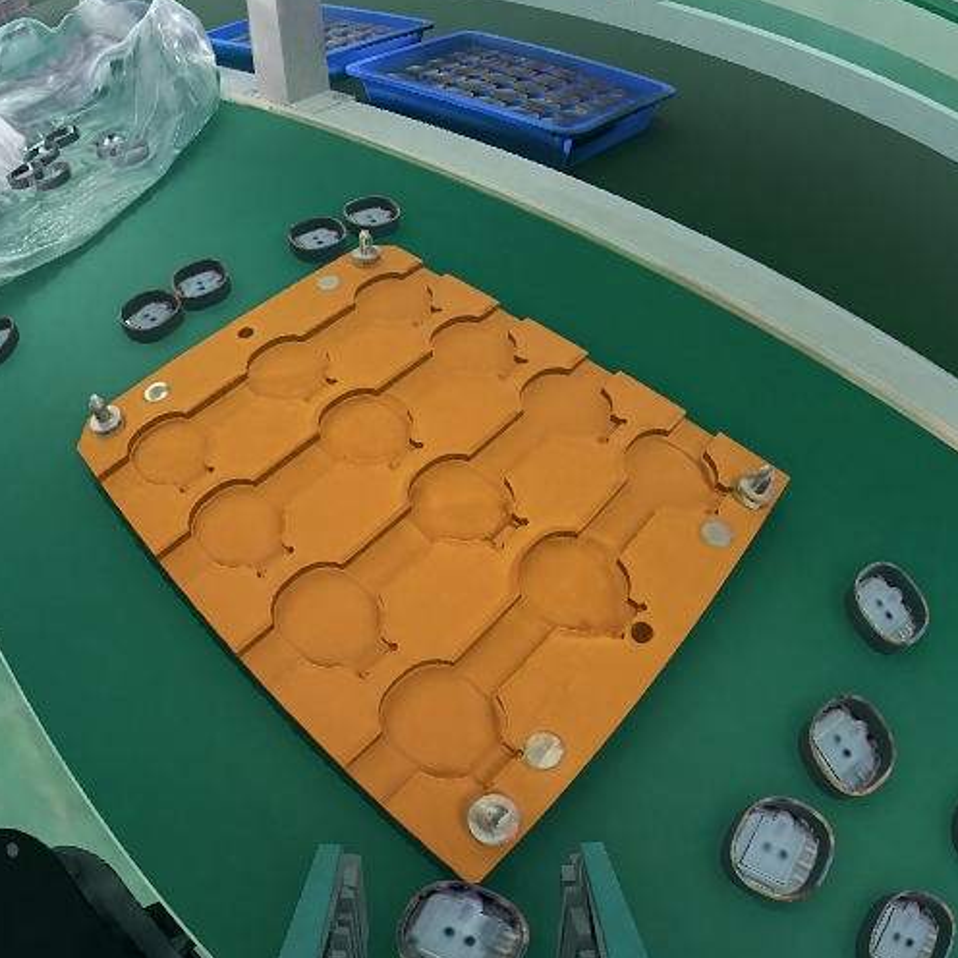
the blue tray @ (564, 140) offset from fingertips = Right by 7 cm; up by 24 cm; forward by 33 cm.
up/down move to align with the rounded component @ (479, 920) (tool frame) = Down by 3 cm.
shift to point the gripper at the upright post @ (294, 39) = Left by 10 cm; up by 31 cm.
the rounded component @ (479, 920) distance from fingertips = 4 cm.
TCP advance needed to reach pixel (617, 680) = 5 cm.
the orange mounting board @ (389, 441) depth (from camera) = 20 cm.
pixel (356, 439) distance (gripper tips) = 14 cm.
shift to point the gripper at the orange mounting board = Left by 2 cm; up by 7 cm.
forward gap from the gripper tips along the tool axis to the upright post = 30 cm.
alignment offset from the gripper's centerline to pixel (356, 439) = Left by 3 cm; up by 7 cm.
